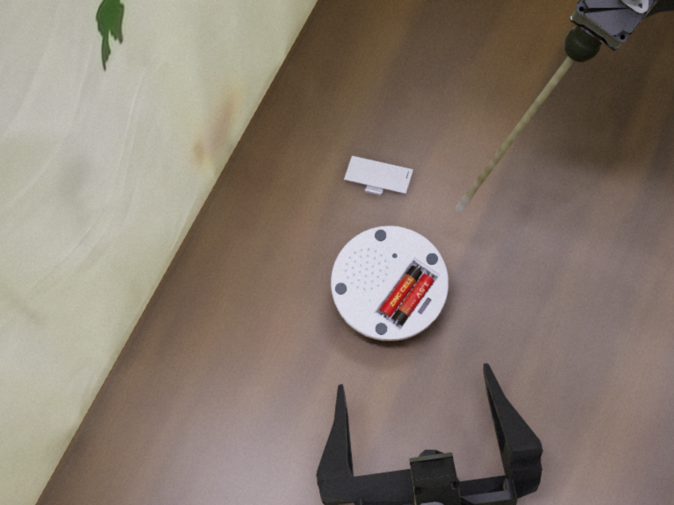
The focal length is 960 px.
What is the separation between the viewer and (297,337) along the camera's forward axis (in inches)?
30.16

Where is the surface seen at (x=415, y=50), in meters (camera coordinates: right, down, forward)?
(0.069, -0.177, 0.841)

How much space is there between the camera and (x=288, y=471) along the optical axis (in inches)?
28.85

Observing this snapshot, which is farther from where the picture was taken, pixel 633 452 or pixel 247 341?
pixel 247 341

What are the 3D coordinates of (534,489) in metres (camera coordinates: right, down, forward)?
(0.135, 0.162, 0.660)

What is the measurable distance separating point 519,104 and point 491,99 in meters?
0.02

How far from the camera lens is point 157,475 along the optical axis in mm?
740

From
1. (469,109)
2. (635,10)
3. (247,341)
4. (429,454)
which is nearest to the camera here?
(635,10)

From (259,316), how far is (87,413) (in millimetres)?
157

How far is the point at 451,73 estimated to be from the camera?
0.83m

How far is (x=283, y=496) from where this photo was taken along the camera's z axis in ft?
2.38

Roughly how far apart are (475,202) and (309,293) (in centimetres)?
15.5

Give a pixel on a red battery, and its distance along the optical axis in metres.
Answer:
(412,295), 0.728 metres

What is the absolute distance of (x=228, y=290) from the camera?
0.78m

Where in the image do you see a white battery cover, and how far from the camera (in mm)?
(355,173), 804 mm

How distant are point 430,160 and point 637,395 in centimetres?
24.9

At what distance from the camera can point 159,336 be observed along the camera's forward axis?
77.6cm

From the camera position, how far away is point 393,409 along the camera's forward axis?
0.74 meters

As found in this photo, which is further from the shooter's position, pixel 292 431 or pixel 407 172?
pixel 407 172
